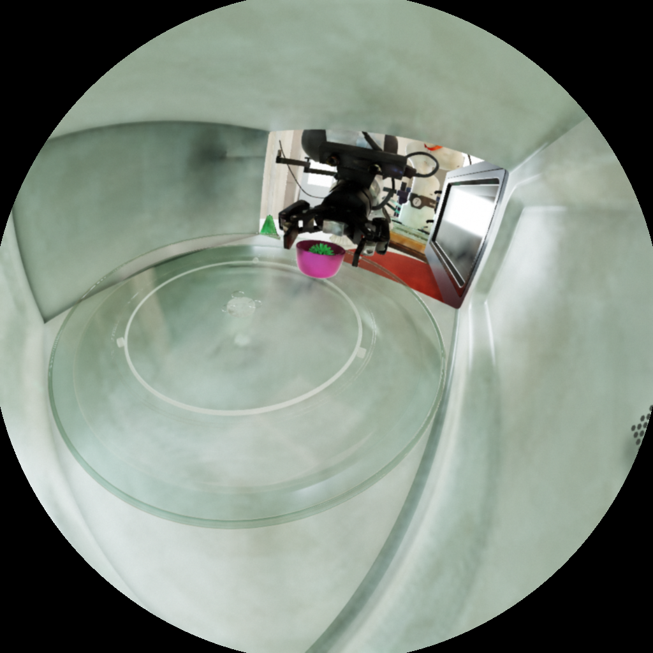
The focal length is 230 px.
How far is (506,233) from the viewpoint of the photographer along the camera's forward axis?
18.3 centimetres

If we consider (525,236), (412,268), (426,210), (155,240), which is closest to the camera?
(525,236)

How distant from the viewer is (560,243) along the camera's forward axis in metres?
0.08

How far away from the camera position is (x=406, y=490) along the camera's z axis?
10.2cm

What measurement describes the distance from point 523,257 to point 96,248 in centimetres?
45.1

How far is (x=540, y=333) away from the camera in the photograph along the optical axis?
0.08 m

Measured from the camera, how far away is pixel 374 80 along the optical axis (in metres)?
0.09

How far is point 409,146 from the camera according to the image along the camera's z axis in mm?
699

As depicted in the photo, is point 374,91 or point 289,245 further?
point 289,245

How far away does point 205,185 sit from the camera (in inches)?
10.88

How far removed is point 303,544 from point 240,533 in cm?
3.0

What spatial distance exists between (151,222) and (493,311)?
0.42 m

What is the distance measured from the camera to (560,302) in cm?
7.0

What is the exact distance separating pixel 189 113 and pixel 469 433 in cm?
39.1

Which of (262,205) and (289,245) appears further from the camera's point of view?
(262,205)

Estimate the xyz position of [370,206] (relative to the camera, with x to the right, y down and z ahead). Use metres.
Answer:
(0.071, -0.192, 0.334)

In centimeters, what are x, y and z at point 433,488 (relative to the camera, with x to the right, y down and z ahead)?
(5.4, 8.2, 8.9)
